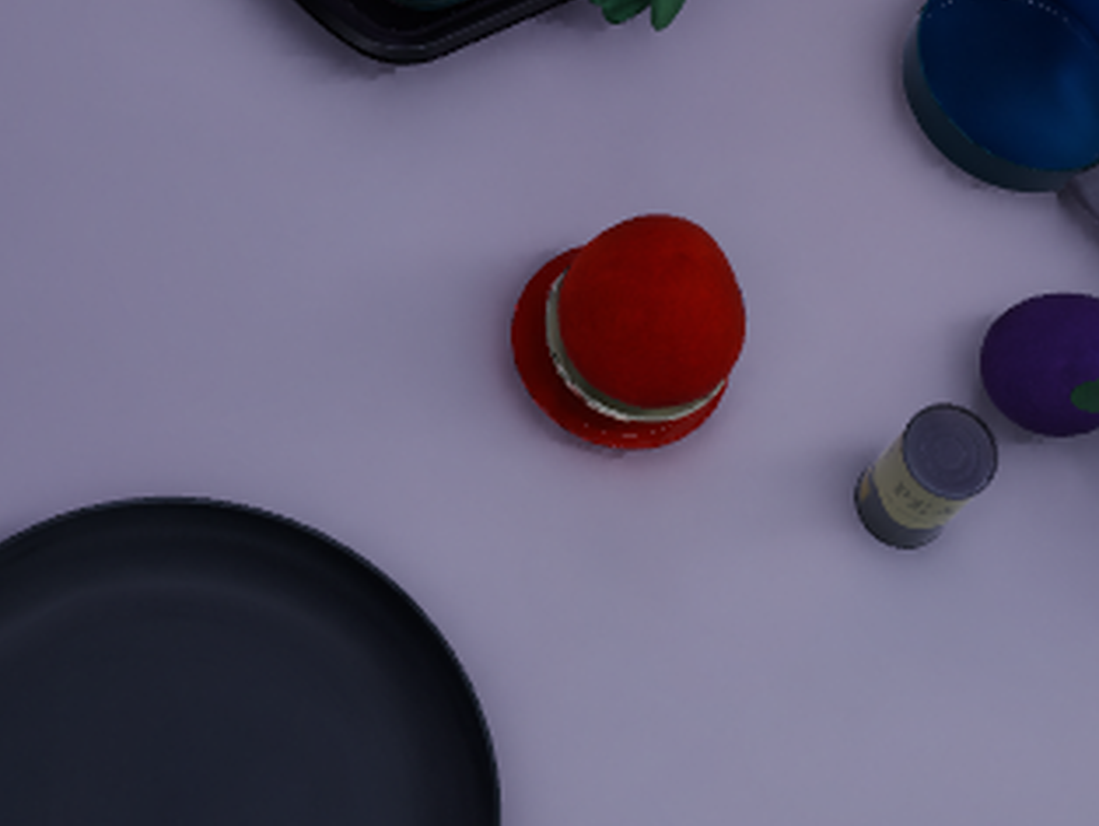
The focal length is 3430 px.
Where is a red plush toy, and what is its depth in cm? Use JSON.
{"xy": [663, 295], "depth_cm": 139.1}
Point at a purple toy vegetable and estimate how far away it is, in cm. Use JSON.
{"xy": [1090, 362], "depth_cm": 149.3}
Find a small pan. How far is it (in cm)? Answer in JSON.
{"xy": [1041, 43], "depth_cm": 162.3}
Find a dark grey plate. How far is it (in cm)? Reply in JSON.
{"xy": [225, 813], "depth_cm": 134.1}
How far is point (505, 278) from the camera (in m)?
1.482
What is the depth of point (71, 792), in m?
1.324
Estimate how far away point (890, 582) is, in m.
1.484
